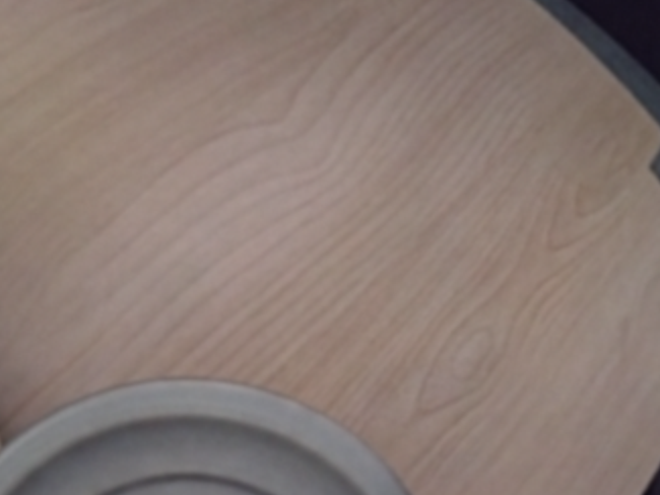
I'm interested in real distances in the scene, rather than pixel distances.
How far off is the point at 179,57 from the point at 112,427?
0.199 meters

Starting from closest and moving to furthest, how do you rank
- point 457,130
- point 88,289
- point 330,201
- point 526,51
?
point 88,289 → point 330,201 → point 457,130 → point 526,51

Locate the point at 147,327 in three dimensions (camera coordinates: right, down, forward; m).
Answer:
(-0.063, 0.027, 0.186)

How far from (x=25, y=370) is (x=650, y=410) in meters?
0.263

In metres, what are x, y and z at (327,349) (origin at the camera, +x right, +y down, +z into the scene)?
(-0.001, 0.036, 0.198)

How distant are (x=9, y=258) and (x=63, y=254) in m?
0.021

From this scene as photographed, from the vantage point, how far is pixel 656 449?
8.69 inches

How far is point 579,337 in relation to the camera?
0.228m

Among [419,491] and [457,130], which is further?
[457,130]

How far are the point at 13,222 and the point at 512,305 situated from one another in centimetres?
19.9

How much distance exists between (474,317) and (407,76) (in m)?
0.114

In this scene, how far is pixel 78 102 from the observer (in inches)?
8.42

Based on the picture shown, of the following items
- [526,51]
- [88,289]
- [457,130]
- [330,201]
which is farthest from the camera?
[526,51]

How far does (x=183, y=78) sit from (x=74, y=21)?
0.209 feet

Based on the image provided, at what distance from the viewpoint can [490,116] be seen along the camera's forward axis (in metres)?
0.260

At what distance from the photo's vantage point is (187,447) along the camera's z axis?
75mm

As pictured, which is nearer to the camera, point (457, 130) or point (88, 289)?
point (88, 289)

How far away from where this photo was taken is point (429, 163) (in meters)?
0.240

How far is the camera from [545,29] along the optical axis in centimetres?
30.0

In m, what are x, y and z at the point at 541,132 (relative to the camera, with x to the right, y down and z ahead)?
(0.105, -0.059, 0.265)

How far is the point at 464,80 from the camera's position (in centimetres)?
26.5

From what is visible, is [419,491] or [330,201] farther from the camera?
[330,201]

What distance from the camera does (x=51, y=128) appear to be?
20.7cm
